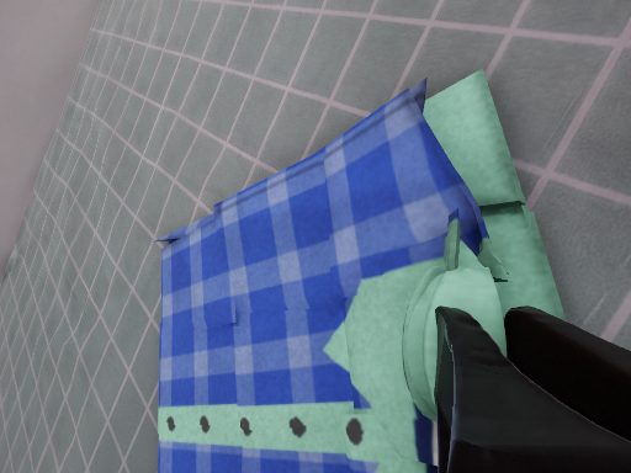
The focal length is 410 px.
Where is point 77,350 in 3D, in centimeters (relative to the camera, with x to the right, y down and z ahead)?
(-22.4, 10.7, 38.4)

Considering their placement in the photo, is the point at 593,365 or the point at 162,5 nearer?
the point at 593,365

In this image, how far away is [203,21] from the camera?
1.089 feet

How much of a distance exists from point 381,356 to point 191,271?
0.147m

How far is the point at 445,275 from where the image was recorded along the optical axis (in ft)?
0.382

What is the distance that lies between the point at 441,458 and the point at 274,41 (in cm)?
25.2

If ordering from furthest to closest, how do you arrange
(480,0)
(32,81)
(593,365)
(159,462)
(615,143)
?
(32,81) → (159,462) → (480,0) → (615,143) → (593,365)

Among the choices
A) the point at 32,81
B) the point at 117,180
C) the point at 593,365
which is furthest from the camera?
the point at 32,81

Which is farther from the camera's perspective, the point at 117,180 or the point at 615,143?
the point at 117,180

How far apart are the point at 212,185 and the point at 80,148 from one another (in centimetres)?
29.5

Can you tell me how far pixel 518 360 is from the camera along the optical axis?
4.10 inches

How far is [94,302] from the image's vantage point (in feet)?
1.238

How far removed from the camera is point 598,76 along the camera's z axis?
137mm

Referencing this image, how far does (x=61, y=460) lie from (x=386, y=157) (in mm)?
403

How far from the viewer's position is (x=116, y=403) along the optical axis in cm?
31.6

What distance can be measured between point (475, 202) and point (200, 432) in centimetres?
19.4

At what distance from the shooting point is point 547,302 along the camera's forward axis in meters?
0.131

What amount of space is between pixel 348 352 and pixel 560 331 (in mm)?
96

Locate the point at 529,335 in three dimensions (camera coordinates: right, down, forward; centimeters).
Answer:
(5.2, 2.4, 9.9)

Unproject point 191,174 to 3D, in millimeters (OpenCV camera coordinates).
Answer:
(-92, -46, 302)

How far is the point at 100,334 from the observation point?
1.171 ft

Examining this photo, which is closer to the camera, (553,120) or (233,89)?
(553,120)

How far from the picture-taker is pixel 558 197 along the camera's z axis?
139 millimetres
